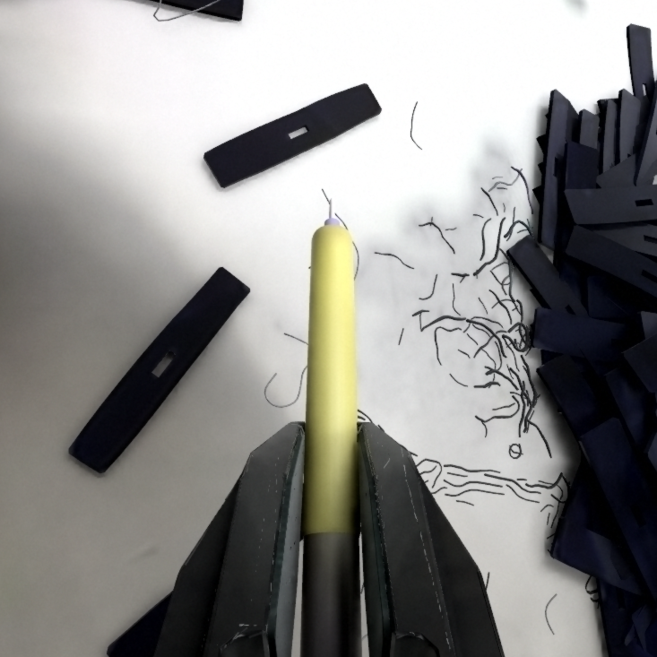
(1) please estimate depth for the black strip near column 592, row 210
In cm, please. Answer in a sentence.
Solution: From the viewpoint of this photo, the black strip near column 592, row 210 is 26.5 centimeters away.
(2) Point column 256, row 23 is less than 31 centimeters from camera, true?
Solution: Yes
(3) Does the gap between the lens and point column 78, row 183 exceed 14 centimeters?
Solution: Yes
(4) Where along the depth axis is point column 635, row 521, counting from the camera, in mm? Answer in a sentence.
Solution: Along the camera's viewing axis, point column 635, row 521 is 238 millimeters out.
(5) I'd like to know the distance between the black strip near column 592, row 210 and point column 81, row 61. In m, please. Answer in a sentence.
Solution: The straight-line distance between the black strip near column 592, row 210 and point column 81, row 61 is 0.260 meters.
